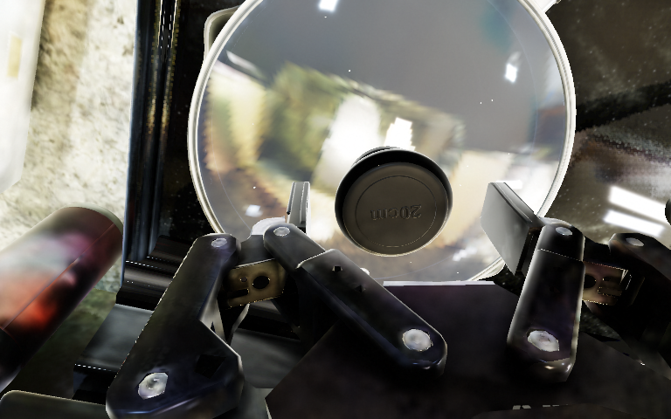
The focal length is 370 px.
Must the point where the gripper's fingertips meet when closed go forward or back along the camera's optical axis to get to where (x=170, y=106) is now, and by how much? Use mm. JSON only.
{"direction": "forward", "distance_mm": 120}

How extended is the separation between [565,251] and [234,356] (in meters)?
0.094

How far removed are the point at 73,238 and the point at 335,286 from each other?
0.344 m

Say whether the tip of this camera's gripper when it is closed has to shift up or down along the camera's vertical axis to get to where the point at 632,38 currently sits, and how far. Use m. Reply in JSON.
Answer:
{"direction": "up", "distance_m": 0.119}

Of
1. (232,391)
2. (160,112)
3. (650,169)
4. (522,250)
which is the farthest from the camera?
(650,169)

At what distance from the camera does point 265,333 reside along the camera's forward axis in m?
0.368

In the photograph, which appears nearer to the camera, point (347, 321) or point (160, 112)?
point (347, 321)

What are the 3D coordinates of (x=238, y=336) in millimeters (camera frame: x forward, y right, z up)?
(356, -93, -121)

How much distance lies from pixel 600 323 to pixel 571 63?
290 mm

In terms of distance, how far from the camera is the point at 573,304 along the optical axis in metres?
0.083

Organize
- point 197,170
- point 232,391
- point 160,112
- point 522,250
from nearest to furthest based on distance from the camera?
point 232,391
point 522,250
point 197,170
point 160,112

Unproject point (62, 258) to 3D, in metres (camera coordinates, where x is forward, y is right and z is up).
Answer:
(0.317, -0.232, -0.042)

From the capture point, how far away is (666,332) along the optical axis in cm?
9.8

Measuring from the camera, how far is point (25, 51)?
0.287 metres

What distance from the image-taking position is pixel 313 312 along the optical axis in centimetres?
9.8

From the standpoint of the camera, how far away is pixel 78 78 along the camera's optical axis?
33.0cm

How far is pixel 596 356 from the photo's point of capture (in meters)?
0.079

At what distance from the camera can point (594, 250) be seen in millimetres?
118

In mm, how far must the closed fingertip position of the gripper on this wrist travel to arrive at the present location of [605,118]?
243

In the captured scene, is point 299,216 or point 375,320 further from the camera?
point 299,216

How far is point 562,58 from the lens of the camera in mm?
178

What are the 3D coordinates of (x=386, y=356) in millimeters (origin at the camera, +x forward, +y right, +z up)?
(73, 10, -29)

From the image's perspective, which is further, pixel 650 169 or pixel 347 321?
pixel 650 169

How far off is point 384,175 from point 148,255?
28.8 centimetres

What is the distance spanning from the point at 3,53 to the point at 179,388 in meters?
0.332

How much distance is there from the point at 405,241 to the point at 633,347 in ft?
0.272

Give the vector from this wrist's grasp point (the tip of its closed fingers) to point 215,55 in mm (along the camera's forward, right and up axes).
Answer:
(3, -83, 65)
